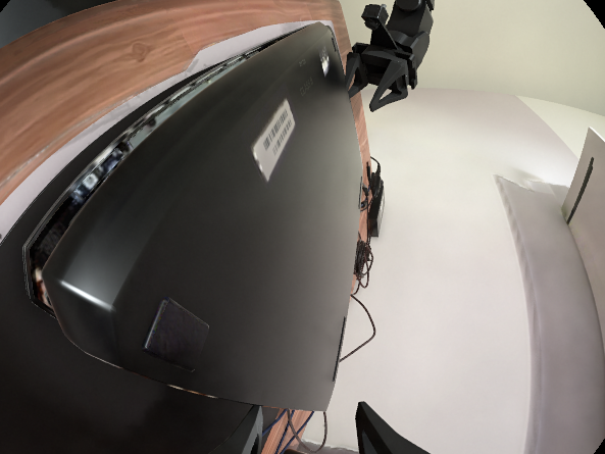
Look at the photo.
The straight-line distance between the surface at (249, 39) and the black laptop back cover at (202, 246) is 18.5 cm.
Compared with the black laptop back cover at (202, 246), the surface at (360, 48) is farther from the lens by 25.8 cm.
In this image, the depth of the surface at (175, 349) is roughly 5.2 cm.
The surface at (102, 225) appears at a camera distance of 4.3 cm.
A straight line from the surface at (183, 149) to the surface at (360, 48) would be 38.7 cm long.
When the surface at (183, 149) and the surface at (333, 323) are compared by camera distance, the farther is the surface at (333, 323).
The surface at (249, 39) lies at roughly 16.4 cm from the camera.
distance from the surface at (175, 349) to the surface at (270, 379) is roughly 6.4 cm
